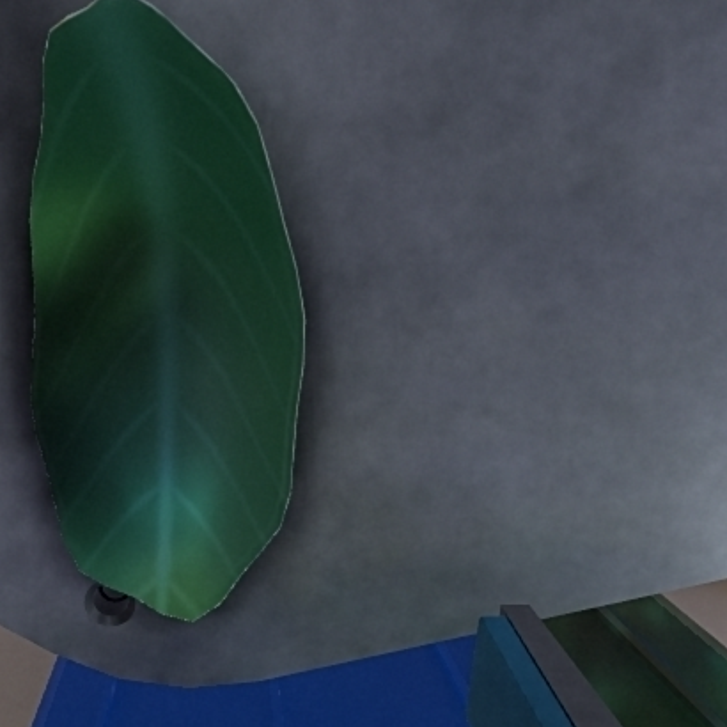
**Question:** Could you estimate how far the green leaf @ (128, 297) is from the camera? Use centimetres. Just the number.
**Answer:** 17.5

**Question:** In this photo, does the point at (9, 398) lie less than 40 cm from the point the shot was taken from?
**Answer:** Yes.

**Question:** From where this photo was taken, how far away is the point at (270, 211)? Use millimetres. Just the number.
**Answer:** 162

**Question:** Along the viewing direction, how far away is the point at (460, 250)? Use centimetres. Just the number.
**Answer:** 19.5

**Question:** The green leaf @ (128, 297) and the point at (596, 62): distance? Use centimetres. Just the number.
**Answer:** 10.8

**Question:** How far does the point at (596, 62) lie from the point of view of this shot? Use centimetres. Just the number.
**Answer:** 19.4

